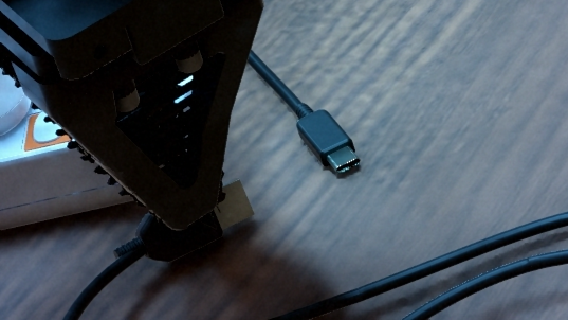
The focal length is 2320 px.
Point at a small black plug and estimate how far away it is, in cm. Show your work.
Position in the image: (323, 137)
Edge pixels: (310, 149), (339, 125)
Span in the image = √((339 - 310)² + (149 - 125)²) = 38 px
Physical span ≈ 1.2 cm
Depth = focal length × physical span / span in the image = 2320 × 1.2 / 38 = 73.3 cm
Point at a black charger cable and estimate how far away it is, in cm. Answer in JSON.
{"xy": [365, 292], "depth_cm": 64.8}
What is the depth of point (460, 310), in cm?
64.4
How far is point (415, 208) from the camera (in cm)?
68.6
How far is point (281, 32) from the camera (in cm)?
78.1
